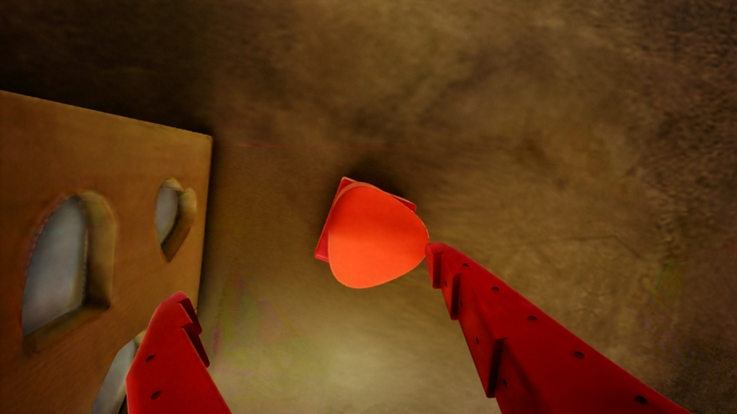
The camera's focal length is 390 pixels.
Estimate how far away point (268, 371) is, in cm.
21.9
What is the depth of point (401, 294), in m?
0.219
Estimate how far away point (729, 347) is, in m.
0.234
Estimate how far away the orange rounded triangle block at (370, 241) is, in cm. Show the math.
Actual size ≈ 3.6 cm
Edges: (342, 283), (398, 200)
Apparent size = √((398 - 342)² + (283 - 200)²) = 100 px
Distance from the camera = focal length × actual size / apparent size = 390 × 3.6 / 100 = 14.0 cm
